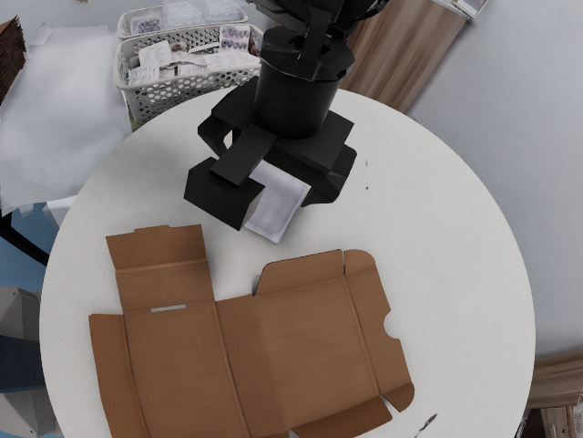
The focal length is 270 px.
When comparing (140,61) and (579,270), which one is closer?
(140,61)

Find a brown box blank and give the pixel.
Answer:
[313, 321]

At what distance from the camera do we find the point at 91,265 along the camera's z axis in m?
0.23

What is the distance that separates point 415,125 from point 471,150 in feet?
2.75

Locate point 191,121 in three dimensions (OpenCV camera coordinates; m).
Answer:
(-0.145, -0.141, 0.350)

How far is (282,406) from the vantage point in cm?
20.7

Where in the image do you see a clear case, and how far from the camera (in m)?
(189,11), 0.402 m

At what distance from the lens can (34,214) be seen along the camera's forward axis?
904 millimetres

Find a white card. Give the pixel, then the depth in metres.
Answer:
(159,55), 0.405 metres

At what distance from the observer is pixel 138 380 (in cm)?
19.3

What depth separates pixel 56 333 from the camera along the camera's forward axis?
0.18m

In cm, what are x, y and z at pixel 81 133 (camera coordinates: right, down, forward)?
(-32.5, -13.2, 30.7)

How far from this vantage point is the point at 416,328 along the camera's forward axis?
28.9 cm

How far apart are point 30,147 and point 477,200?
0.81m

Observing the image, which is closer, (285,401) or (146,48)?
(285,401)

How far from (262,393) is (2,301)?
2.870 feet

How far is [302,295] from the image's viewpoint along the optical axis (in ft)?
0.86

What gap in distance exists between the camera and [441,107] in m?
1.12

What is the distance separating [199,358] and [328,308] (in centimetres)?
13.7

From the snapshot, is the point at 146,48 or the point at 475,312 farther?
the point at 146,48
